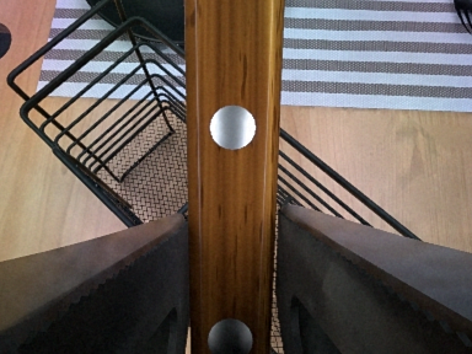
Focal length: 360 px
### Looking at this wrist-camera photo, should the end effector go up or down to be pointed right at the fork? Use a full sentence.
Going by the hand-eye camera, the hand must shift toward the fork up.

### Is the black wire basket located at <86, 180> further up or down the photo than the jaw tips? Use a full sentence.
The black wire basket located at <86, 180> is further up in the photo.

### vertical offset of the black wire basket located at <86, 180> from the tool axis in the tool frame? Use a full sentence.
The up/down move of the end effector in its own frame that lines it up with the black wire basket located at <86, 180> is 1.8 cm down.

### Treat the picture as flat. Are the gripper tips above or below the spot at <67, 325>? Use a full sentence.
In the picture, the gripper tips are above the spot at <67, 325>.

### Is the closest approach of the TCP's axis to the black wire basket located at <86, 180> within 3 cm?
no

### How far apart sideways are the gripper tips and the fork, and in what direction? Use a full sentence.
The left/right gap between the gripper fingers and the fork measures 21.5 cm to the right.

